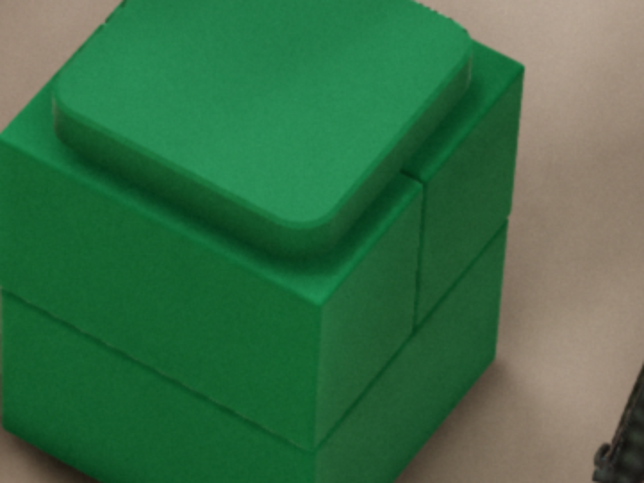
The 3D distance between the spot at pixel x=209, y=414 and the green block located at x=257, y=319 comes to sixteen millimetres.
The camera is separated from the spot at pixel x=209, y=414 by four hundred eighty-one millimetres.
The spot at pixel x=54, y=384 and the spot at pixel x=102, y=4 sit about fifty-five millimetres from each other.
The z-distance from the camera to the green block located at x=257, y=319 is four hundred sixty-eight millimetres.
The spot at pixel x=482, y=466 lies at roughly five hundred one millimetres from the camera.
The estimated depth of the spot at pixel x=327, y=193 from the camera is four hundred sixty-four millimetres.
